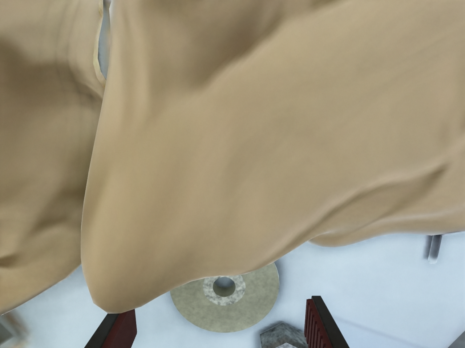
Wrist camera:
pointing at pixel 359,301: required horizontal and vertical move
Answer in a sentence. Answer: In its own frame, the gripper should go toward pixel 359,301 by 3.5 inches to the right and 0.8 inches down.
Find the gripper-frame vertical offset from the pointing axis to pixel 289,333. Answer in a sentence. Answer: To bring the jaws onto pixel 289,333 vertically in the wrist view, the gripper should travel 1.5 inches down.
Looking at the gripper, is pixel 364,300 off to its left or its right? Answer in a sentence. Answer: In the photo, pixel 364,300 is found to the right of the gripper.
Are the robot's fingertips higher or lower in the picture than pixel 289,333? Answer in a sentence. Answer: The robot's fingertips are higher in the picture.
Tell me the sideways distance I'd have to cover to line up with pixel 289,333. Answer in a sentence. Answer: Relative to the jaws, the side-to-side position of pixel 289,333 is 1.7 inches to the right.
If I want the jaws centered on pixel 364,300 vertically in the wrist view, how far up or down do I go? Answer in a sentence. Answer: The gripper's vertical error to pixel 364,300, expressed in its own frame, is 0.8 inches down.
